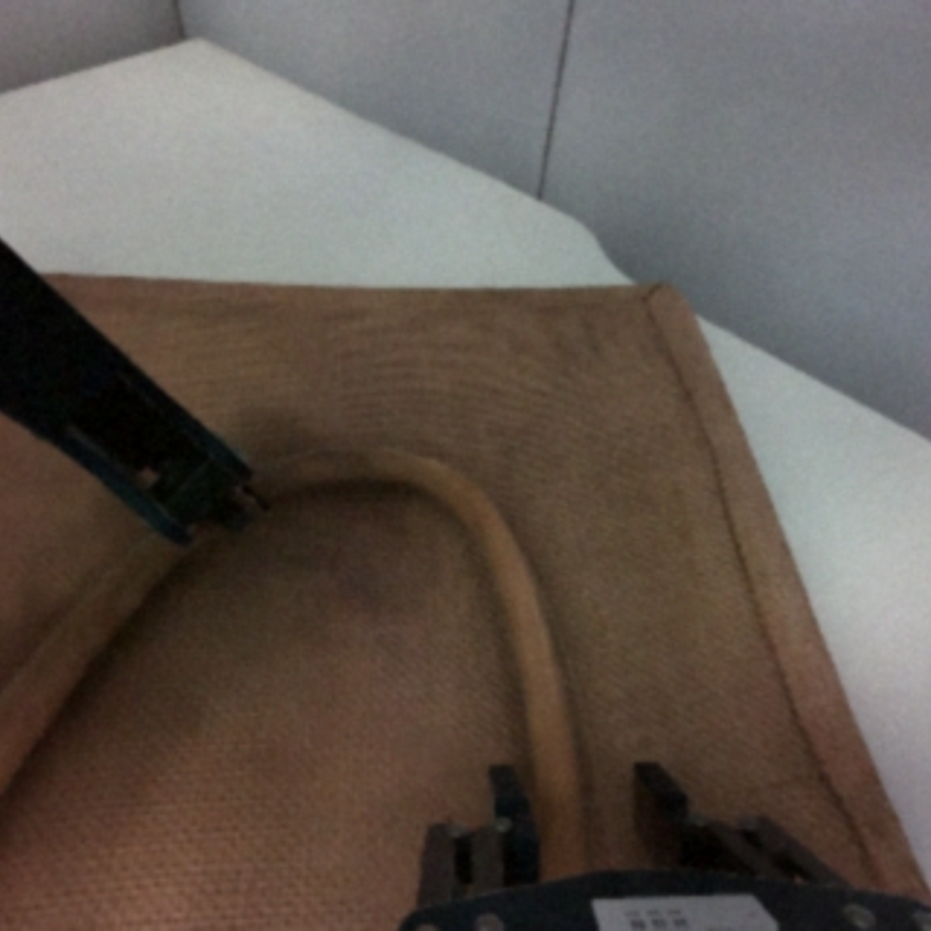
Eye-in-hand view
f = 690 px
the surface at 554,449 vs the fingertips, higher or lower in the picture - Higher.
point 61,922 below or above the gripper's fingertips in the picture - Below.
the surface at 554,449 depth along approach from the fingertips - 3.7 inches.
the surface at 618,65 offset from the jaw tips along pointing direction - 6.7 inches.
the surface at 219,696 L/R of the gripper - Left.
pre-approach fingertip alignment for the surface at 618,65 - Right: 2.5 inches, then up: 11.2 inches.
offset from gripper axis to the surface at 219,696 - Left: 3.9 inches, then up: 0.7 inches.
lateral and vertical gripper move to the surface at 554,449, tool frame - Right: 0.6 inches, then up: 3.6 inches.
